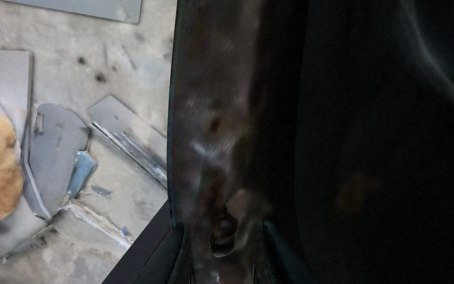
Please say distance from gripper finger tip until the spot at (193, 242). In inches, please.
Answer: 0.6 inches
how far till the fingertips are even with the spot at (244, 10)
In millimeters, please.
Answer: 19 millimeters
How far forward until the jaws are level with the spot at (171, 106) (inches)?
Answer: 0.7 inches
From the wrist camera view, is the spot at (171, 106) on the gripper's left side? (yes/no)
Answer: yes
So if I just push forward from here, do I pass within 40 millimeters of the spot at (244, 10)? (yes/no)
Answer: no
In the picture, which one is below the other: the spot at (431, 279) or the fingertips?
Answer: the spot at (431, 279)
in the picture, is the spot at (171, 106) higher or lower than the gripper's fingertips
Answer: higher
